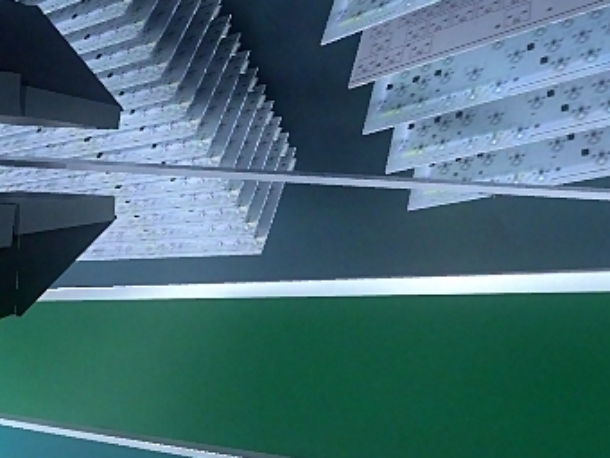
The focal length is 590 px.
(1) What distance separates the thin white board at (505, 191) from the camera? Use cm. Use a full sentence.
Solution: The camera sees the thin white board at (505, 191) at a depth of 13 cm.
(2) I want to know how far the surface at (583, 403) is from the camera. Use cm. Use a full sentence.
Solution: The distance from the camera to the surface at (583, 403) is 73 cm.
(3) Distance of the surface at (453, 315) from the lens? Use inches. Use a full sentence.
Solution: From the viewpoint of this photo, the surface at (453, 315) is 29 in away.
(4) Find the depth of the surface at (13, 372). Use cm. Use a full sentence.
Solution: The surface at (13, 372) appears at a camera distance of 159 cm.
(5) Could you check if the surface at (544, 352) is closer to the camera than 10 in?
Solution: no
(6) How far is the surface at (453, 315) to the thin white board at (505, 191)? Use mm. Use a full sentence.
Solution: The distance of the surface at (453, 315) from the thin white board at (505, 191) is about 638 mm.
